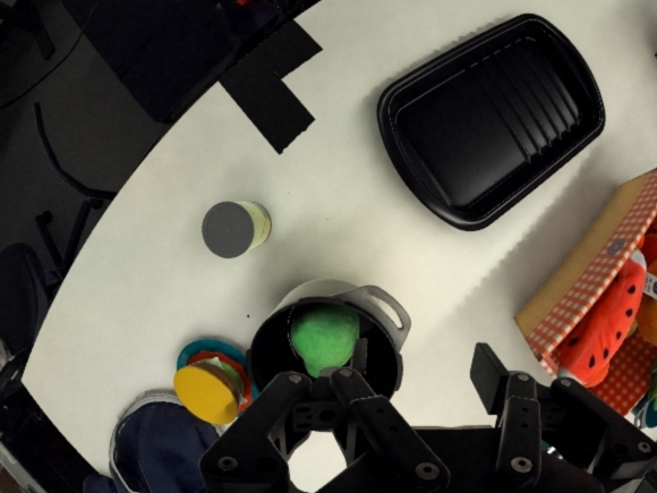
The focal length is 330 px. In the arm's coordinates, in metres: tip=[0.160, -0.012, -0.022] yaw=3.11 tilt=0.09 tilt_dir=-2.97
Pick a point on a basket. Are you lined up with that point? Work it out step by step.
Basket: pixel (648, 211)
Where the gripper would land: (401, 315)
Error right in the picture ≈ 0.229 m
Error up in the picture ≈ 0.098 m
Picture right, in the arm's axes = (cos(yaw), sin(yaw)) = (cos(3.11), sin(3.11)) = (-1.000, 0.032)
Picture up, in the arm's axes = (-sin(yaw), cos(yaw)) = (-0.032, -1.000)
Move = error right × picture right + error up × picture up = 0.229 × (-1.000, 0.032) + 0.098 × (-0.032, -1.000) = (-0.232, -0.091) m
New position = tip + move = (0.160, -0.012) + (-0.232, -0.091) = (-0.072, -0.103) m
Length of the move = √((-0.232)² + (-0.091)²) = 0.249 m
Lined up (within 0.02 m)? 0.249 ≥ 0.02, so no
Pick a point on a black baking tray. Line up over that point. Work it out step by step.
Black baking tray: pixel (466, 153)
Where the gripper would land: (401, 315)
Error right in the picture ≈ 0.067 m
Error up in the picture ≈ 0.132 m
Picture right, in the arm's axes = (cos(yaw), sin(yaw)) = (cos(3.11), sin(3.11)) = (-1.000, 0.032)
Picture up, in the arm's axes = (-sin(yaw), cos(yaw)) = (-0.032, -1.000)
Move = error right × picture right + error up × picture up = 0.067 × (-1.000, 0.032) + 0.132 × (-0.032, -1.000) = (-0.071, -0.130) m
New position = tip + move = (0.160, -0.012) + (-0.071, -0.130) = (0.089, -0.142) m
Length of the move = √((-0.071)² + (-0.130)²) = 0.148 m
Lined up already (within 0.02 m)? 0.148 ≥ 0.02, so no
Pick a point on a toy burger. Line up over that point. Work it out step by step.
Toy burger: pixel (211, 394)
Where the gripper would land: (401, 315)
Error right in the picture ≈ -0.164 m
Error up in the picture ≈ -0.109 m
Picture right, in the arm's axes = (cos(yaw), sin(yaw)) = (cos(3.11), sin(3.11)) = (-1.000, 0.032)
Picture up, in the arm's axes = (-sin(yaw), cos(yaw)) = (-0.032, -1.000)
Move = error right × picture right + error up × picture up = -0.164 × (-1.000, 0.032) + (-0.109) × (-0.032, -1.000) = (0.167, 0.104) m
New position = tip + move = (0.160, -0.012) + (0.167, 0.104) = (0.327, 0.092) m
Length of the move = √(0.167² + 0.104²) = 0.197 m
Lined up already (within 0.02 m)? 0.197 ≥ 0.02, so no
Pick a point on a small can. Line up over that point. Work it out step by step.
Small can: pixel (231, 240)
Where the gripper would land: (401, 315)
Error right in the picture ≈ -0.129 m
Error up in the picture ≈ 0.043 m
Picture right, in the arm's axes = (cos(yaw), sin(yaw)) = (cos(3.11), sin(3.11)) = (-1.000, 0.032)
Picture up, in the arm's axes = (-sin(yaw), cos(yaw)) = (-0.032, -1.000)
Move = error right × picture right + error up × picture up = -0.129 × (-1.000, 0.032) + 0.043 × (-0.032, -1.000) = (0.128, -0.047) m
New position = tip + move = (0.160, -0.012) + (0.128, -0.047) = (0.288, -0.059) m
Length of the move = √(0.128² + (-0.047)²) = 0.136 m
Lined up already (within 0.02 m)? 0.136 ≥ 0.02, so no
